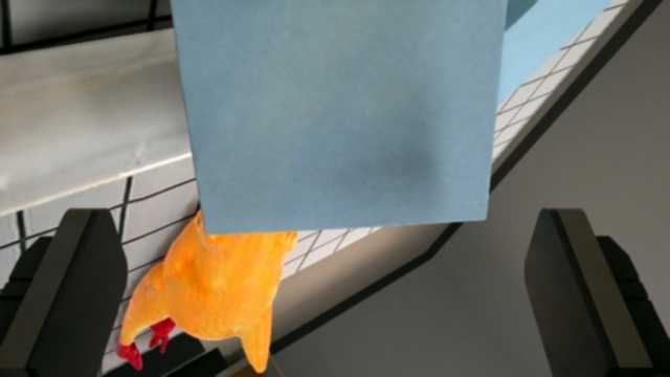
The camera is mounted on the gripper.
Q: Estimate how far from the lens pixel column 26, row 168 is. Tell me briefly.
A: It's 16.8 centimeters away.
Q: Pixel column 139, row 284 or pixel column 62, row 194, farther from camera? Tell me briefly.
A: The more distant is pixel column 139, row 284.
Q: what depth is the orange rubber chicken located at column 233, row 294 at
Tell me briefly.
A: It's 34.5 centimeters away.
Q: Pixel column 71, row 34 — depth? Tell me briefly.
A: I'd estimate 19.6 centimeters.
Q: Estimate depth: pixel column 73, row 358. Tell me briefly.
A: It's 10.4 centimeters away.
